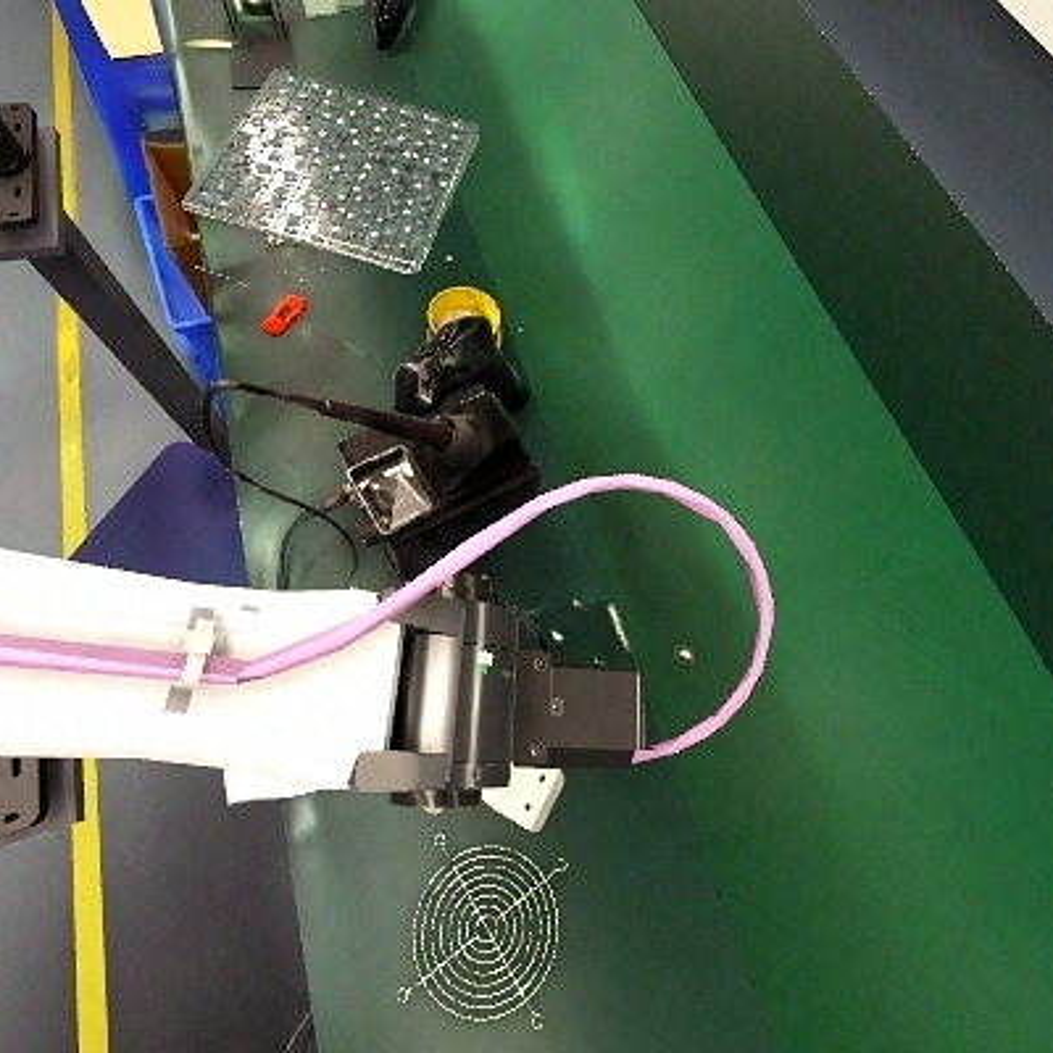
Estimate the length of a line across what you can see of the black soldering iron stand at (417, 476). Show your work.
Physical size ~ 14.0 cm
Edges: (363, 505), (515, 426)
Size in pixels = sqrt((515 - 363)**2 + (505 - 426)**2) = 171 px
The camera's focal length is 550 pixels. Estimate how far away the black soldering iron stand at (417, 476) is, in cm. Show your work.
Depth = focal length * physical size / size in pixels = 550 * 14.0 / 171 = 45.0 cm
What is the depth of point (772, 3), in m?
1.035
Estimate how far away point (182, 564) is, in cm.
82.9
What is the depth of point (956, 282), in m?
0.802
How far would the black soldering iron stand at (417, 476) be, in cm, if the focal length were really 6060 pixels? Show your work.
Depth = focal length * physical size / size in pixels = 6060 * 14.0 / 171 = 496.1 cm
